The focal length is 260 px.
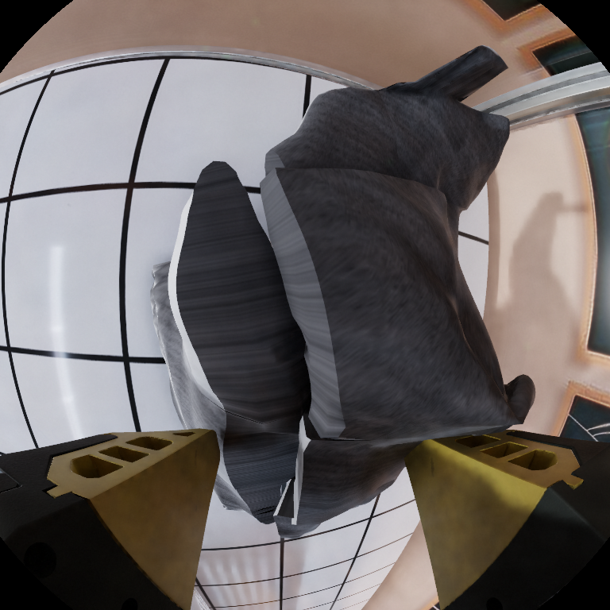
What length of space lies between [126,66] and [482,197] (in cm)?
31.9

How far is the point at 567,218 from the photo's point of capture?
146 mm

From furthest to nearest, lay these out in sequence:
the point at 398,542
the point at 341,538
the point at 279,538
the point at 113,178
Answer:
the point at 398,542 → the point at 341,538 → the point at 279,538 → the point at 113,178

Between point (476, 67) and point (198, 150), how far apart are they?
14.5cm

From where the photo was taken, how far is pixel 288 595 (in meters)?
0.21

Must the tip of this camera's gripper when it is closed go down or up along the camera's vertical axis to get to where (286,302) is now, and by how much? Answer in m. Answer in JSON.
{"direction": "up", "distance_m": 0.050}

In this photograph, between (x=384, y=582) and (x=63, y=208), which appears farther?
(x=384, y=582)

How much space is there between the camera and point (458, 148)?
0.300 ft

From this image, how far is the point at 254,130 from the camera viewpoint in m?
0.13

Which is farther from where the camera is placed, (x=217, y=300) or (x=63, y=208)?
(x=63, y=208)

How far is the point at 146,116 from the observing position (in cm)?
11.0

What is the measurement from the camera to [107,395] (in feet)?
0.41

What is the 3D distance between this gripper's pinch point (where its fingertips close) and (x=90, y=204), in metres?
0.17

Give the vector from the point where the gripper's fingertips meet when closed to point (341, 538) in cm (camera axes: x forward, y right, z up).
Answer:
(12.8, 3.8, -21.1)

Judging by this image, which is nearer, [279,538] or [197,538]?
[197,538]

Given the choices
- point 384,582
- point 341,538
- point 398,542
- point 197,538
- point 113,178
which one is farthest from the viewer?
point 384,582

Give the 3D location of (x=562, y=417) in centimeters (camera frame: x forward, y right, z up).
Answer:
(14.3, 23.7, -10.3)

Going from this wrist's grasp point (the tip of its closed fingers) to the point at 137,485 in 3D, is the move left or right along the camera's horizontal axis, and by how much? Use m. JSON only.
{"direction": "left", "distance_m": 0.035}

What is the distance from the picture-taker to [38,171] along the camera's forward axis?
0.09 meters

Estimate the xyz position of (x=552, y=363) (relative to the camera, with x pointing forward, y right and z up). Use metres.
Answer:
(0.164, 0.230, -0.054)

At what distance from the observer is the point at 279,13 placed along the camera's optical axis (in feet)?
0.39

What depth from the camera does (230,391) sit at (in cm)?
7.0

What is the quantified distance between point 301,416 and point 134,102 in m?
0.19

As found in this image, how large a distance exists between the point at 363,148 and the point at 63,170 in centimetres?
16.9

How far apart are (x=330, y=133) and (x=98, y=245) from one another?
13.3cm

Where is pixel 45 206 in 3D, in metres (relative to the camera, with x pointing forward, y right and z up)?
(0.096, -0.157, 0.060)

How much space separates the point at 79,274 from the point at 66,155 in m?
0.08
